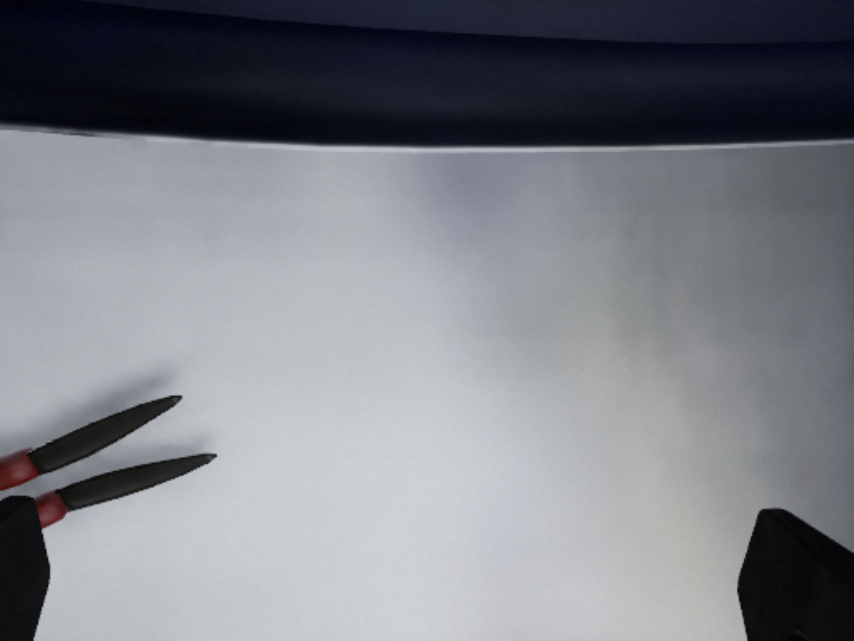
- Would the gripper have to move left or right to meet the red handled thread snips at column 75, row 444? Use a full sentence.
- For alignment with the red handled thread snips at column 75, row 444, the direction of travel is left.
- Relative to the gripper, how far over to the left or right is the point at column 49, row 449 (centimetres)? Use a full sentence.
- The horizontal offset in the image from the tool tip to the point at column 49, row 449 is 7.5 cm to the left.
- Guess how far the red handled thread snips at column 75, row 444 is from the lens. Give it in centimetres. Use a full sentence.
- Looking through the camera, the red handled thread snips at column 75, row 444 are about 18.8 cm away.
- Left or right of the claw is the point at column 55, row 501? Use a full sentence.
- Aligning the TCP with the point at column 55, row 501 requires a shift to the left.
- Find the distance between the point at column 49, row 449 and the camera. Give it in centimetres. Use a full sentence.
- Measured from the camera, the point at column 49, row 449 is 18.8 cm away.
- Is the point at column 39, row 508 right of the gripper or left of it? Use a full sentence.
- In the photo, the point at column 39, row 508 is found to the left of the gripper.
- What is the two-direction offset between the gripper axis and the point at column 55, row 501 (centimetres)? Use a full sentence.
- The in-plane displacement from the gripper axis to the point at column 55, row 501 amounts to 7.5 cm to the left and 4.9 cm down.
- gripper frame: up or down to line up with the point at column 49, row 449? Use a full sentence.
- To aim directly at the point at column 49, row 449, the end effector must shift, in its own frame, down.
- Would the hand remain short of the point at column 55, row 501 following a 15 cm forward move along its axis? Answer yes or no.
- No.
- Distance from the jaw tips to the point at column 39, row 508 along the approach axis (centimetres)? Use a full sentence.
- In the gripper's forward direction, the gap from the tips to the point at column 39, row 508 measures 6.1 cm.
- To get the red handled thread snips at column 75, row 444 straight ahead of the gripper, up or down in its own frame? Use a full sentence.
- To aim directly at the red handled thread snips at column 75, row 444, the end effector must shift, in its own frame, down.
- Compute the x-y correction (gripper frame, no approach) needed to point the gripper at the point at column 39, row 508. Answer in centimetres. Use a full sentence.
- The sideways and vertical offset from the gripper's axis to the point at column 39, row 508 is 7.8 cm to the left and 4.9 cm down.
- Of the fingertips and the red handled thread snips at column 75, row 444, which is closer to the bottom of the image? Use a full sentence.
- The fingertips are nearer the bottom of the image than the red handled thread snips at column 75, row 444.
